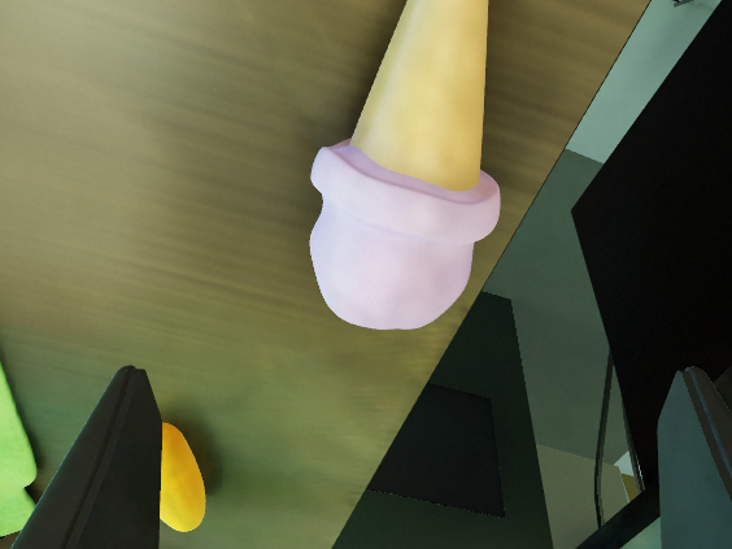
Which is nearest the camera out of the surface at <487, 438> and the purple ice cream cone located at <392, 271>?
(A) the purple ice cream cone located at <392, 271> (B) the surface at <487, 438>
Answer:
A
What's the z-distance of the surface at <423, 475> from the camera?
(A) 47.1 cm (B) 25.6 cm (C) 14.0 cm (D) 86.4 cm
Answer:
D
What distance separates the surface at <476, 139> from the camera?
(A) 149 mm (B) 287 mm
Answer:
A
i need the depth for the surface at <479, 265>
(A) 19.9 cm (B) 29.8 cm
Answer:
A
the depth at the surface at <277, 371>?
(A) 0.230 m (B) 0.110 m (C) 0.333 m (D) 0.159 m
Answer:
A
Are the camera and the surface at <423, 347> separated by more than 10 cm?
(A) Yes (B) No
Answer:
A
